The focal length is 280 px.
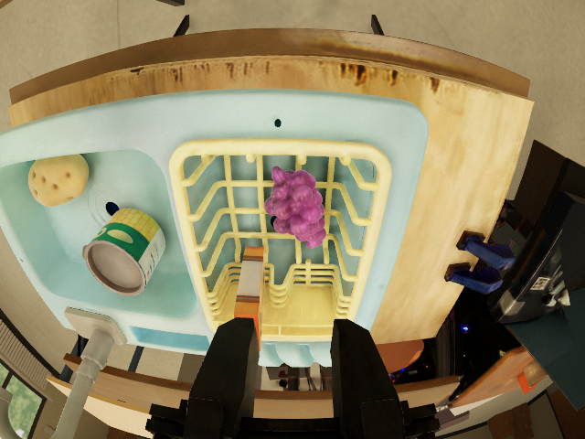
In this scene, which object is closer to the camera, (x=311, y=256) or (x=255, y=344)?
(x=255, y=344)

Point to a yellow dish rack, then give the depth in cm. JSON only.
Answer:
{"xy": [317, 315], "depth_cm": 23.4}

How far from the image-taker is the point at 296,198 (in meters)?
0.177

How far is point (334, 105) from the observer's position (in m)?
0.137

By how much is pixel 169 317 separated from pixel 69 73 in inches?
10.58

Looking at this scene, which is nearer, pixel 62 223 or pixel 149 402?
pixel 62 223

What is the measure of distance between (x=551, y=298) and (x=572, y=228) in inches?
7.52

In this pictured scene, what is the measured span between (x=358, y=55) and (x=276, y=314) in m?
0.231

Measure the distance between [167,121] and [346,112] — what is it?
9.9 cm

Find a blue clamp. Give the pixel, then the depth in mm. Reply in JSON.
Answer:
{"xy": [468, 279], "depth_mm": 292}

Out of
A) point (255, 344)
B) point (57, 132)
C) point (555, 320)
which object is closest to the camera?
point (255, 344)

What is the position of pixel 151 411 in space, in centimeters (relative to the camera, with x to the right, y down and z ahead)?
(-4.9, 6.6, 7.3)

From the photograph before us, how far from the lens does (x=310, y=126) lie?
0.471 feet

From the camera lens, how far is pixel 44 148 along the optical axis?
0.143 metres

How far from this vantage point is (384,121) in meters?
0.141

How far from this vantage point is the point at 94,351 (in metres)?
0.222

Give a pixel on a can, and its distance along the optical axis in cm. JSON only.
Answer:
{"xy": [134, 228], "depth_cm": 21.9}

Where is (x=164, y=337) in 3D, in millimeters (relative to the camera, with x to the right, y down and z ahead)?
(-147, 134, 278)

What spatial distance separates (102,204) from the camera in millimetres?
239

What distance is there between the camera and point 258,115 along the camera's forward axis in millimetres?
140

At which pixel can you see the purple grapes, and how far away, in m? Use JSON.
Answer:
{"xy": [299, 219], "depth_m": 0.186}

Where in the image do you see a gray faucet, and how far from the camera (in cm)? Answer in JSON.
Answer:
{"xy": [90, 356], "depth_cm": 21.6}
